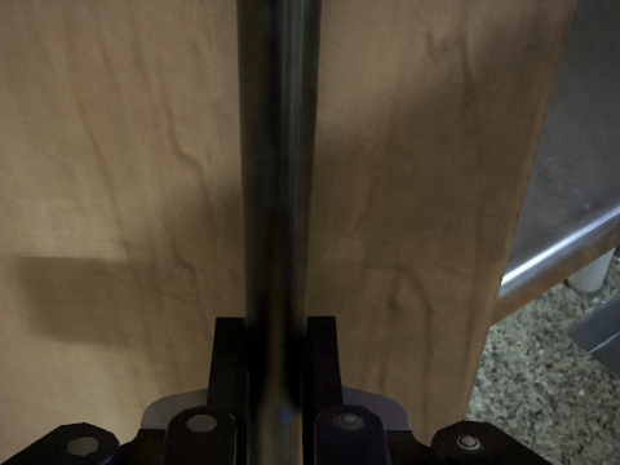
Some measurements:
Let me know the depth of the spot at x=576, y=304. 166.7 cm
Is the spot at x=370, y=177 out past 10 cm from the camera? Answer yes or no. yes
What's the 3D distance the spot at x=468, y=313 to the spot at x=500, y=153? 4.7 cm
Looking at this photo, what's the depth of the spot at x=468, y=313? 20.5 cm
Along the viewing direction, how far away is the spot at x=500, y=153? 17.3 cm
